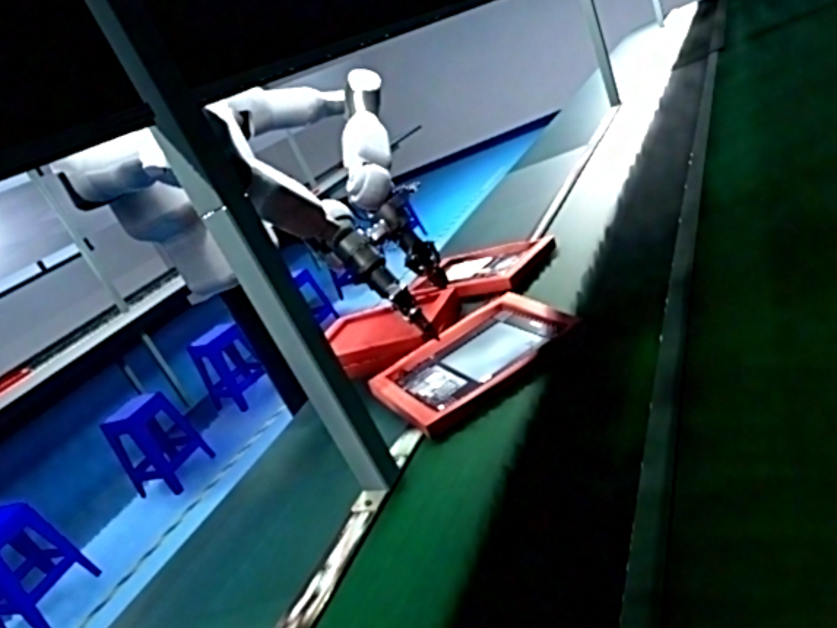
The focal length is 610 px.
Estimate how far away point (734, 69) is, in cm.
225.4
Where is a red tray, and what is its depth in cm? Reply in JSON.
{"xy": [535, 254], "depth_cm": 135.9}
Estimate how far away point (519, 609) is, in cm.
60.5
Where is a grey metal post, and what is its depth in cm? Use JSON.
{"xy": [357, 444], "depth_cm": 83.5}
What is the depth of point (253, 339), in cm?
141.3
